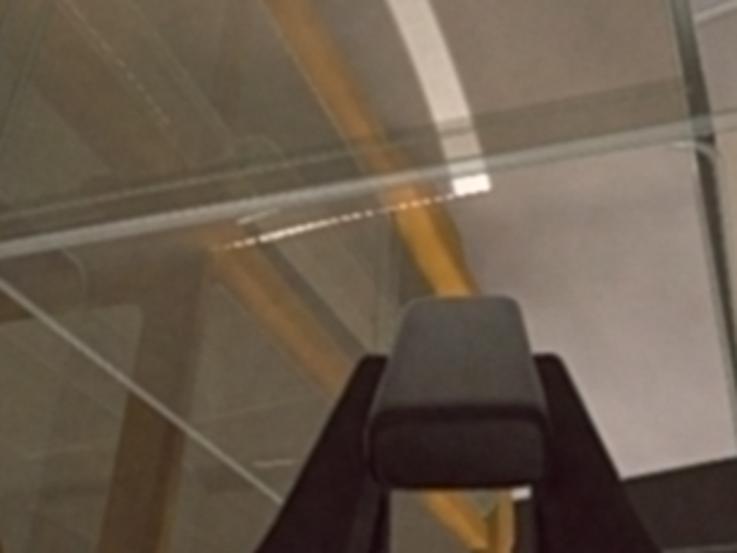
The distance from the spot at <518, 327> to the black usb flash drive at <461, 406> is 36 millimetres.
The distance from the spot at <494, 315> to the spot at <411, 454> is 43 millimetres.
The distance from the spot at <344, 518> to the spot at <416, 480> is 9 millimetres.
